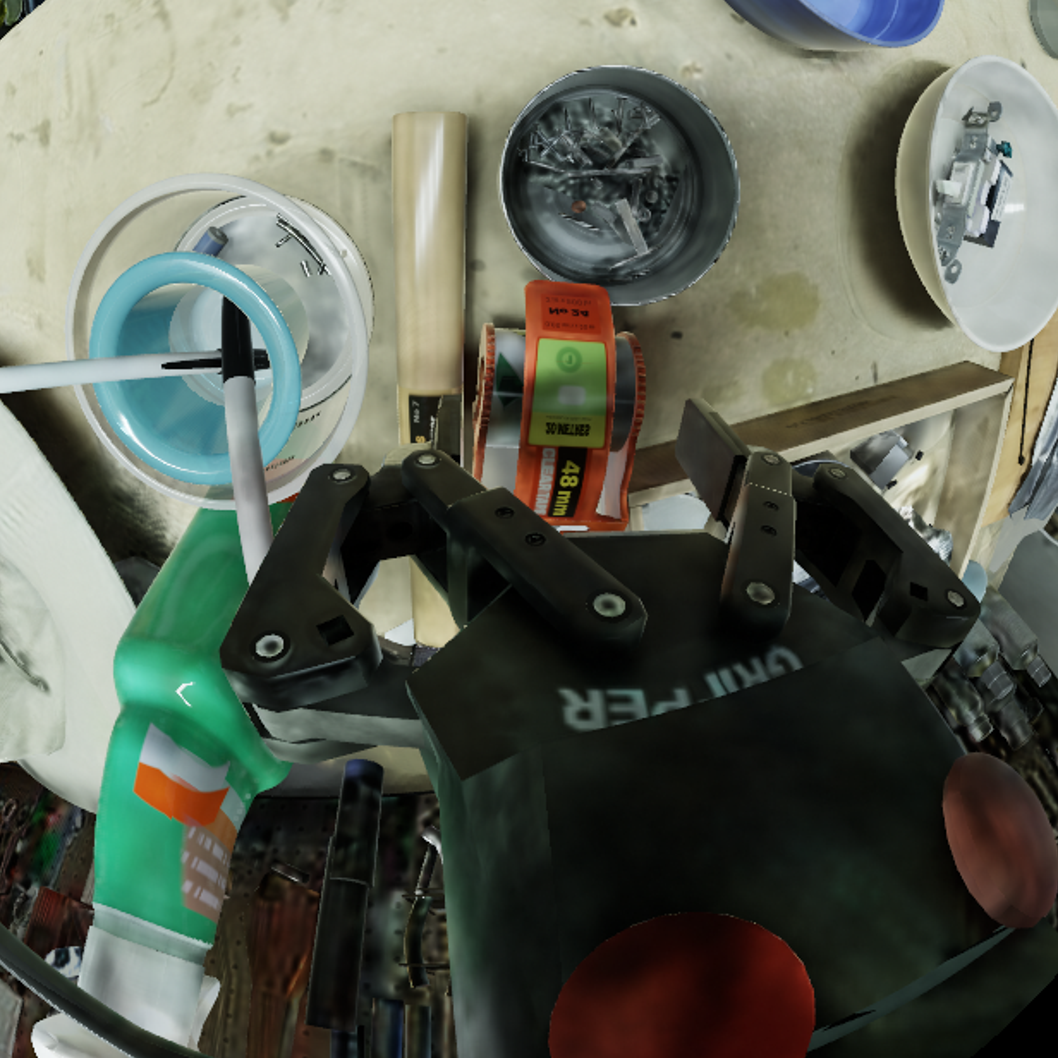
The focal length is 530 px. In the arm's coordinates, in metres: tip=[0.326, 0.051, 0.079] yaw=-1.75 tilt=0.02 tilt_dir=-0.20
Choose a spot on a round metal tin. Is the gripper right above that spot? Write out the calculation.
Round metal tin: at (693, 222)
Where the gripper would land: (564, 397)
Offset right in the picture ≈ 0.057 m
Offset up in the picture ≈ 0.062 m
Picture right, in the arm's axes = (cos(yaw), sin(yaw)) = (cos(-1.75), sin(-1.75)) = (-0.178, -0.984)
Picture up, in the arm's axes = (-sin(yaw), cos(yaw)) = (0.984, -0.178)
Move = offset right · picture right + offset up · picture up = 0.057 · (-0.178, -0.984) + 0.062 · (0.984, -0.178) = (0.051, -0.067) m
Goal = tip + move = (0.326, 0.051) + (0.051, -0.067) = (0.377, -0.016) m
Distance to move = √(0.051² + (-0.067)²) = 0.084 m
Lined up (within 0.02 m)? 0.084 ≥ 0.02, so no
